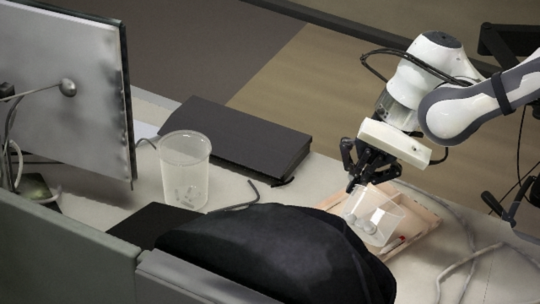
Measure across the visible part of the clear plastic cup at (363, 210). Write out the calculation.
Physical span ≈ 10.4 cm
Endpoints: (347, 198), (392, 232)
Apparent span = √((392 − 347)² + (232 − 198)²) = 56 px
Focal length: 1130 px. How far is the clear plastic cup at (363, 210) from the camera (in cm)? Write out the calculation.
Depth = focal length × physical span ÷ apparent span = 1130 × 10.4 ÷ 56 = 209.9 cm
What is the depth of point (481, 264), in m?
2.196
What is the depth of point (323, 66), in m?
4.019
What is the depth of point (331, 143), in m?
3.669
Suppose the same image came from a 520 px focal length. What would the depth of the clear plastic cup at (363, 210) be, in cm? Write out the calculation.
Depth = focal length × physical span ÷ apparent span = 520 × 10.4 ÷ 56 = 96.6 cm
